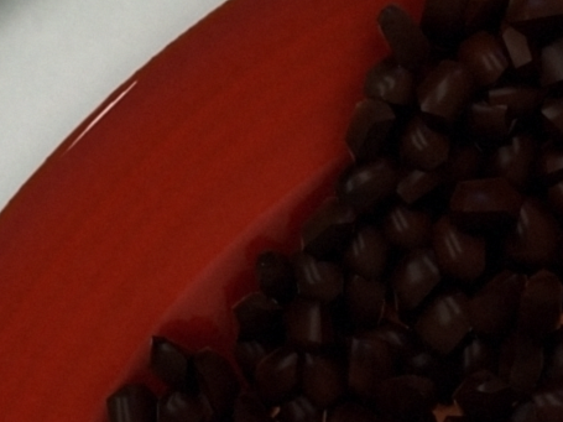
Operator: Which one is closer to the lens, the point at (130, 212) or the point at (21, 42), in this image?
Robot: point at (130, 212)
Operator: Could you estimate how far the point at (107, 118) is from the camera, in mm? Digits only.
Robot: 95
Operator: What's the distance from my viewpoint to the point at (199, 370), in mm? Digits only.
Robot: 80
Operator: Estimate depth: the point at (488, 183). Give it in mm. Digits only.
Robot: 80
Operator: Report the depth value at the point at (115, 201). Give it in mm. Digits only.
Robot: 93
